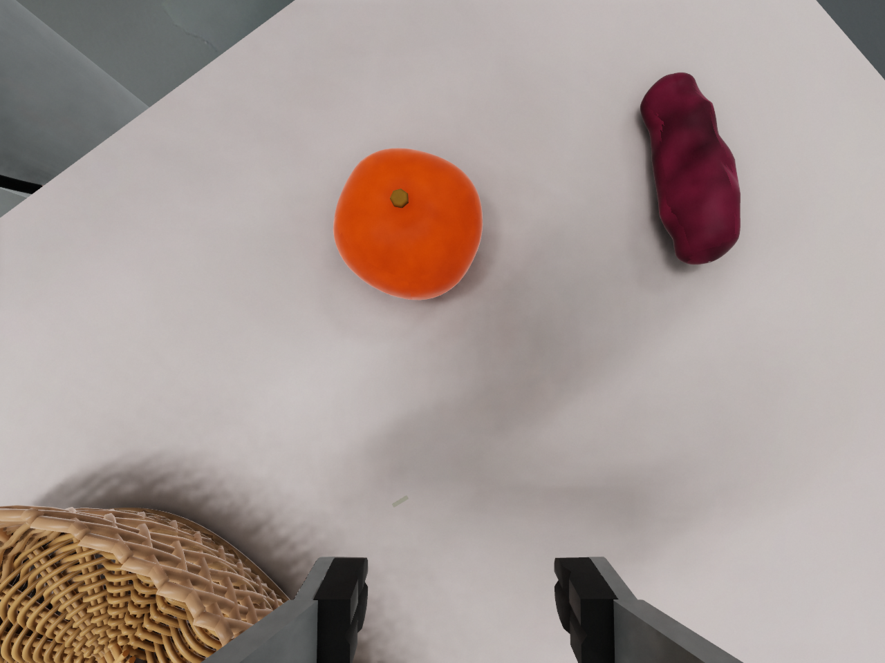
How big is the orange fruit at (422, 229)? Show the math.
Real span ≈ 6.9 cm
Edges: (340, 194), (476, 252)
Span in pixels = sqrt((476 - 340)^2 + (252 - 194)^2) = 148 px
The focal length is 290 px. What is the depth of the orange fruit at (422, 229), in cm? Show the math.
Distance from the camera = focal length * real span / span in pixels = 290 * 6.9 / 148 = 13.5 cm
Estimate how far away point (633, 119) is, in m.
0.185
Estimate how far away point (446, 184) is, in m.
0.129
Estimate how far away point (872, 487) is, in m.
0.173
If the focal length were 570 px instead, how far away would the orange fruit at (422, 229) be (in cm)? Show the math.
Distance from the camera = focal length * real span / span in pixels = 570 * 6.9 / 148 = 26.6 cm
